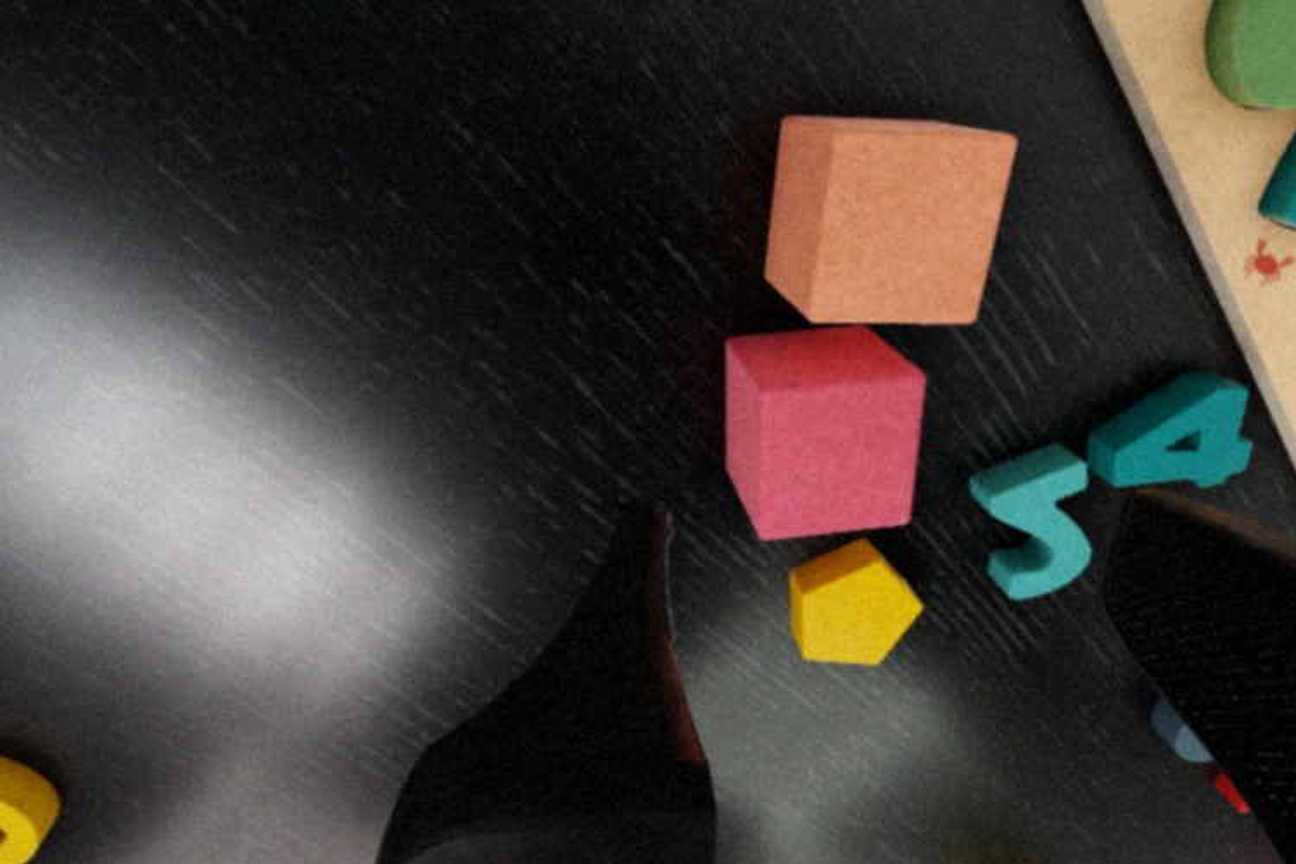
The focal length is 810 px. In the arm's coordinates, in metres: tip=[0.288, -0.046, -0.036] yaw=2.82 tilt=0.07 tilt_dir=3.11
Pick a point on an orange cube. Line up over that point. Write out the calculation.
Orange cube: pixel (913, 215)
Where the gripper would land: (801, 421)
Gap right in the image ~ 0.017 m
Gap up in the image ~ 0.040 m
Image right, in the arm's axes = (cos(yaw), sin(yaw)) = (cos(2.82), sin(2.82)) = (-0.949, 0.316)
Image up, in the arm's axes = (-sin(yaw), cos(yaw)) = (-0.316, -0.949)
Move = gap right * image right + gap up * image up = 0.017 * (-0.949, 0.316) + 0.040 * (-0.316, -0.949) = (-0.029, -0.033) m
Goal = tip + move = (0.288, -0.046) + (-0.029, -0.033) = (0.259, -0.079) m
Distance to move = sqrt((-0.029)**2 + (-0.033)**2) = 0.044 m
Lined up before the move (within 0.02 m)? 0.044 >= 0.02, so no
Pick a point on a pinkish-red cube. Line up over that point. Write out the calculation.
Pinkish-red cube: pixel (840, 425)
Where the gripper would land: (801, 421)
Gap right in the image ~ 0.009 m
Gap up in the image ~ -0.001 m
Image right, in the arm's axes = (cos(yaw), sin(yaw)) = (cos(2.82), sin(2.82)) = (-0.949, 0.316)
Image up, in the arm's axes = (-sin(yaw), cos(yaw)) = (-0.316, -0.949)
Move = gap right * image right + gap up * image up = 0.009 * (-0.949, 0.316) + (-0.001) * (-0.316, -0.949) = (-0.008, 0.004) m
Goal = tip + move = (0.288, -0.046) + (-0.008, 0.004) = (0.280, -0.042) m
Distance to move = sqrt((-0.008)**2 + 0.004**2) = 0.009 m
Lined up before the move (within 0.02 m)? 0.009 < 0.02, so yes
